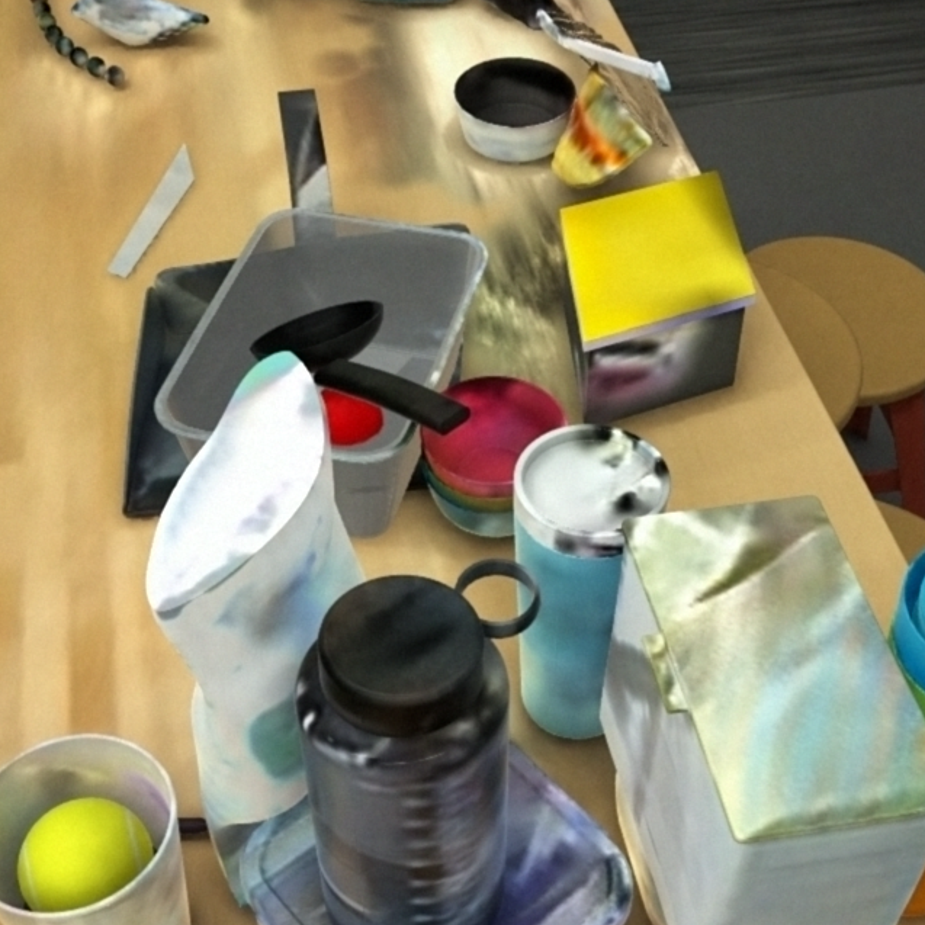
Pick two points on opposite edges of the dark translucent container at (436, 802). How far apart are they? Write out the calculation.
Real size ~ 8.6 cm
Opposite edges: (309, 804), (506, 802)
Size in pixels = sqrt((506 - 309)**2 + (804 - 802)**2) = 197 px
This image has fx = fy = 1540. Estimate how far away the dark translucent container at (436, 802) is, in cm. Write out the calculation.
Distance from the camera = focal length * real size / size in pixels = 1540 * 8.6 / 197 = 67.2 cm
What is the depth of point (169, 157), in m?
1.324
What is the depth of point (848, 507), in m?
1.058
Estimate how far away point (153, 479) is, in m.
1.048
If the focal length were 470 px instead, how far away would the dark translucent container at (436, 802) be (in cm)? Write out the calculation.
Distance from the camera = focal length * real size / size in pixels = 470 * 8.6 / 197 = 20.5 cm
